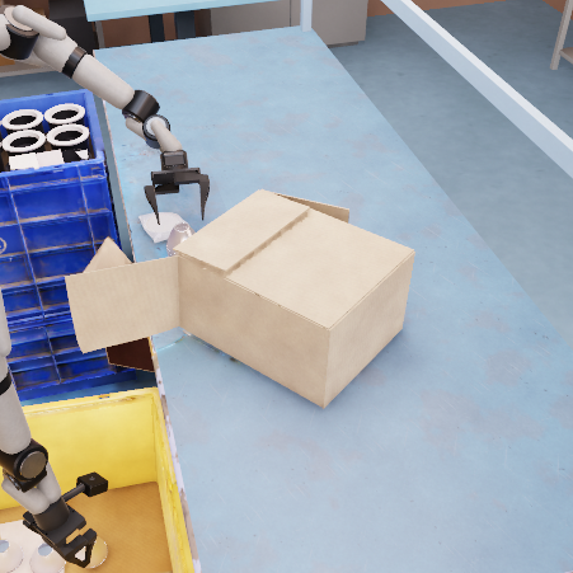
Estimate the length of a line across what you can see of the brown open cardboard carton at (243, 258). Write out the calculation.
Real size ≈ 31.8 cm
Opposite edges: (222, 351), (259, 190)
Size in the image = √((259 - 222)² + (351 - 190)²) = 165 px
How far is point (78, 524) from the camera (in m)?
1.271
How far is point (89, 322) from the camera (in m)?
1.315
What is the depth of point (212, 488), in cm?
114.1
